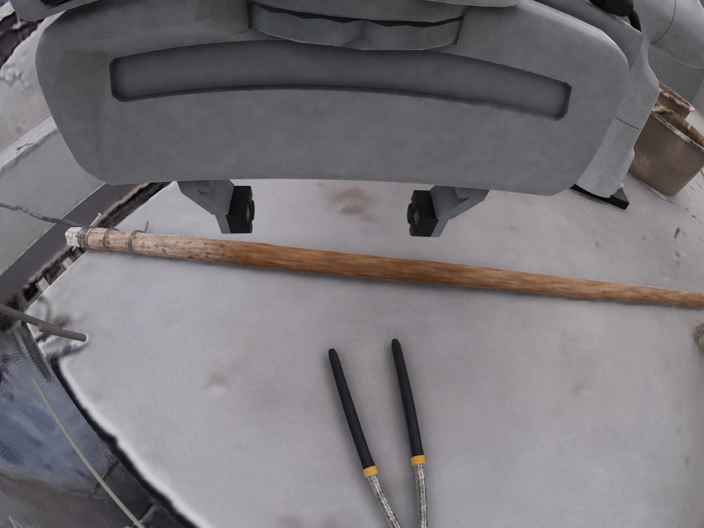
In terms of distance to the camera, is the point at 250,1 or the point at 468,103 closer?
the point at 250,1

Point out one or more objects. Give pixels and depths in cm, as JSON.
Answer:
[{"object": "brown wooden pole", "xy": [440, 277], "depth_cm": 34.8}]

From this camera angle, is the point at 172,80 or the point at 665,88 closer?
the point at 172,80

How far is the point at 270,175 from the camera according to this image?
4.60 inches

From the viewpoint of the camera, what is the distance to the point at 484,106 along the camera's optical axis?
0.094 m

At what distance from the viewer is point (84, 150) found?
0.300ft

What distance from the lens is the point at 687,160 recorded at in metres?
0.481

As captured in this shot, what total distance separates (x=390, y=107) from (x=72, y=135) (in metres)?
0.104

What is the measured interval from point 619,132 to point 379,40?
57.2cm

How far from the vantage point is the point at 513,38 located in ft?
0.238

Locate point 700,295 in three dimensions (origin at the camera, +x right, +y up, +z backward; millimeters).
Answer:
(560, -50, -358)

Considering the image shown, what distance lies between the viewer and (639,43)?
0.247 feet

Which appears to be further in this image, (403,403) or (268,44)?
(403,403)

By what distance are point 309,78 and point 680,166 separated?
856 millimetres

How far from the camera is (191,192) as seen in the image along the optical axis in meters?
0.131

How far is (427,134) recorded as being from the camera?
0.339ft

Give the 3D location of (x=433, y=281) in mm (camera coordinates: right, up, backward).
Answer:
(84, -18, -351)
